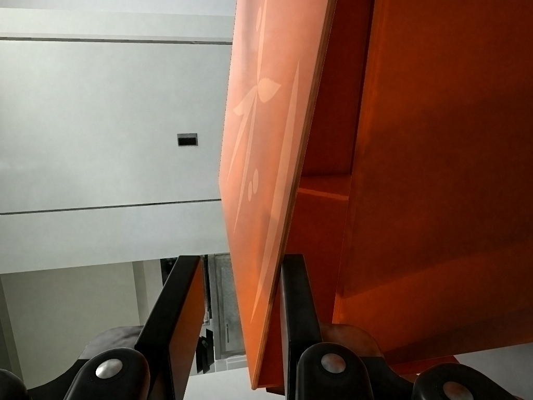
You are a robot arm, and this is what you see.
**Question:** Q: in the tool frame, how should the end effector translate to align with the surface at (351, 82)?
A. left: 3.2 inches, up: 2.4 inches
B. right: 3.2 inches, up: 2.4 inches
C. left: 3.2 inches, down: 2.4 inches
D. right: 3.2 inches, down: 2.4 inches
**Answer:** B

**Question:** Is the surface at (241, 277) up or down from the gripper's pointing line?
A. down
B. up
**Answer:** A

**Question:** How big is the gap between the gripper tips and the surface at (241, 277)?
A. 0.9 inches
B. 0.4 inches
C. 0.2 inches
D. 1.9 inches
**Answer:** D

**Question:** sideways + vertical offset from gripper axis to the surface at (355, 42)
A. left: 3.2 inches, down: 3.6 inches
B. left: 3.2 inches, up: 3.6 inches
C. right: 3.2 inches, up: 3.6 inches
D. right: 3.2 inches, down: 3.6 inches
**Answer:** C

